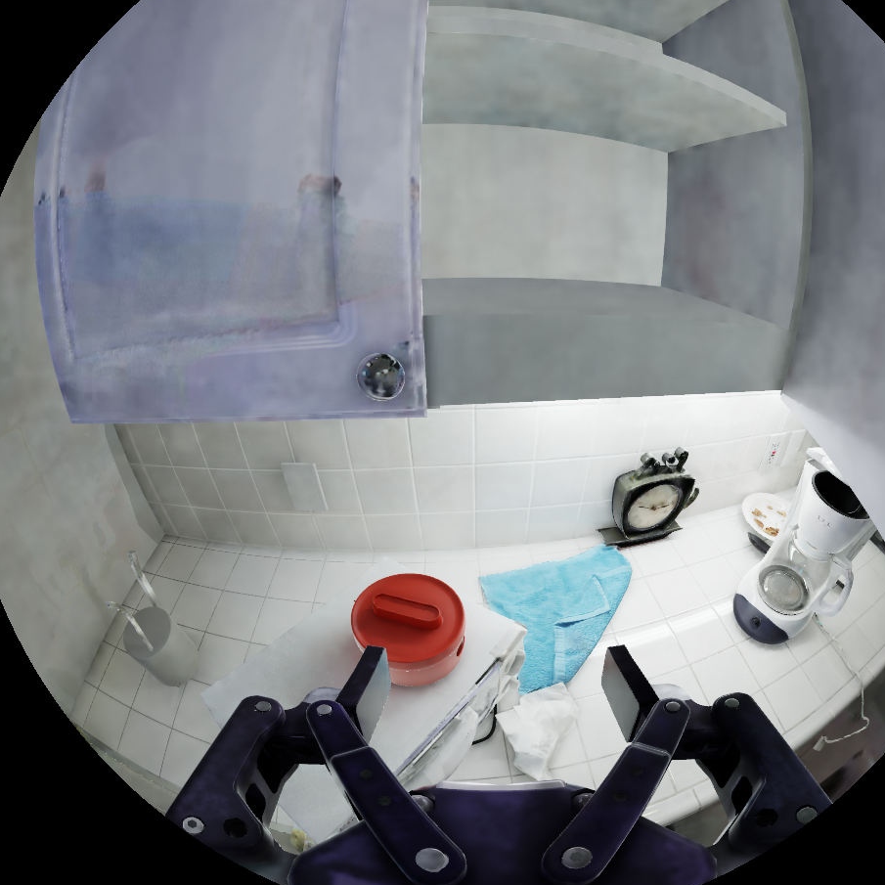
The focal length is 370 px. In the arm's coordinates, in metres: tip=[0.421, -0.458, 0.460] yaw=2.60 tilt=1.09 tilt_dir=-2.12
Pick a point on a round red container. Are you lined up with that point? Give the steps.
Round red container: at (401, 602)
Spot straight below the gripper: (488, 774)
Error right in the picture ≈ -0.092 m
Error up in the picture ≈ 0.143 m
Picture right, in the arm's axes = (cos(yaw), sin(yaw)) = (cos(2.60), sin(2.60)) = (-0.857, 0.516)
Picture up, in the arm's axes = (-sin(yaw), cos(yaw)) = (-0.516, -0.857)
Move = error right × picture right + error up × picture up = -0.092 × (-0.857, 0.516) + 0.143 × (-0.516, -0.857) = (0.005, -0.170) m
New position = tip + move = (0.421, -0.458) + (0.005, -0.170) = (0.426, -0.628) m
Distance to move = √(0.005² + (-0.170)²) = 0.170 m
Lined up (within 0.02 m)? 0.170 ≥ 0.02, so no
